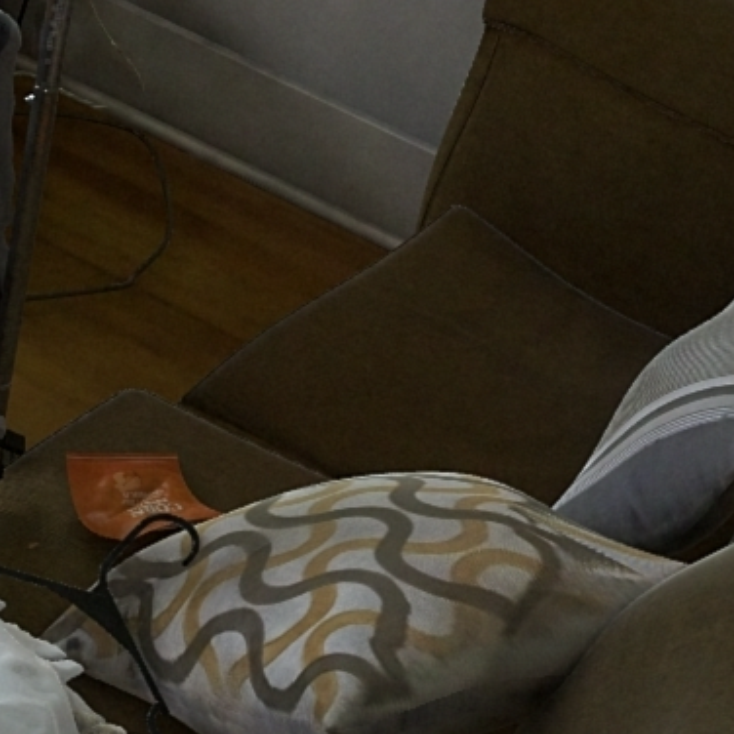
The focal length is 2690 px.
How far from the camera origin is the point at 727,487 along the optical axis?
7.662 feet

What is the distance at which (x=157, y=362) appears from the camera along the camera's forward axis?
11.476 ft

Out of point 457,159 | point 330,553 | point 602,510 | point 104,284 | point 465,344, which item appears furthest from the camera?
point 104,284

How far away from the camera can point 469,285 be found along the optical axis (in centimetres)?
297.3

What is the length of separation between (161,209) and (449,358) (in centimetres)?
103.0

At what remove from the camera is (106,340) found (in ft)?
11.523

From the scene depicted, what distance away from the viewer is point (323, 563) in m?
2.185

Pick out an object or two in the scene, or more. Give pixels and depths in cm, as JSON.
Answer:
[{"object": "black hanger", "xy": [96, 608], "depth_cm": 226.8}, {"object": "metal clothes rack", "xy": [18, 252], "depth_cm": 264.9}, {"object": "wavy patterned pillow", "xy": [303, 604], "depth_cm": 213.3}]

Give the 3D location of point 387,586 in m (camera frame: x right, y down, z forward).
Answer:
(0.016, 0.174, 2.133)

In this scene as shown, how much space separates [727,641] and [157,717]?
1.782ft

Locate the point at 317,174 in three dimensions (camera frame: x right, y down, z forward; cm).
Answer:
(-7.0, -27.1, 380.7)

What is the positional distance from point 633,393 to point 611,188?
0.478 meters

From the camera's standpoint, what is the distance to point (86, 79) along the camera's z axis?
12.904ft

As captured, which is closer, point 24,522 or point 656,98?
point 24,522

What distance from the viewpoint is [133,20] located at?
3841mm

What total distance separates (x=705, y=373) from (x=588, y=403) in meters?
0.319

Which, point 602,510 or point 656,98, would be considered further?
point 656,98

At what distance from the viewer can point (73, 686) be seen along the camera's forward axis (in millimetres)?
2312
